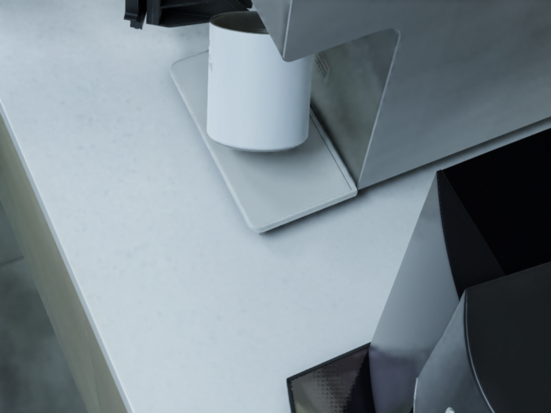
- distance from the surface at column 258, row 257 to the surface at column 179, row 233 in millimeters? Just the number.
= 68
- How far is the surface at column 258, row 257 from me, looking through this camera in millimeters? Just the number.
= 1034
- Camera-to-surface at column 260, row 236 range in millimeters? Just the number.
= 1043
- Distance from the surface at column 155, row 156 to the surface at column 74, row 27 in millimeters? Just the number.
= 152
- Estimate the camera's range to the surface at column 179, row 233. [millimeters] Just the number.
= 1039
